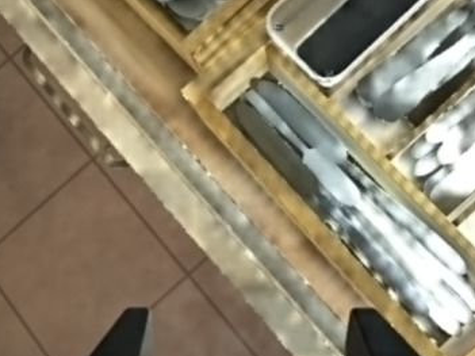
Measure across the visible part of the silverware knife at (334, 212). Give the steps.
Physical size ≈ 21.9 cm
Edges: (236, 105), (428, 315)
Size in the image = √((428 - 236)² + (315 - 105)²) = 285 px
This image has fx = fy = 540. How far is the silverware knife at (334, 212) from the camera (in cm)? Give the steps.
Distance from the camera = focal length · physical size / size in the image = 540 · 21.9 / 285 = 41.5 cm
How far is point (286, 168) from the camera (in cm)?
44.1
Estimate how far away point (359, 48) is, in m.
0.45
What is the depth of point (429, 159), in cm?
43.3
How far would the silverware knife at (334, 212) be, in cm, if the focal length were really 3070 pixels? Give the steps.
Distance from the camera = focal length · physical size / size in the image = 3070 · 21.9 / 285 = 235.9 cm
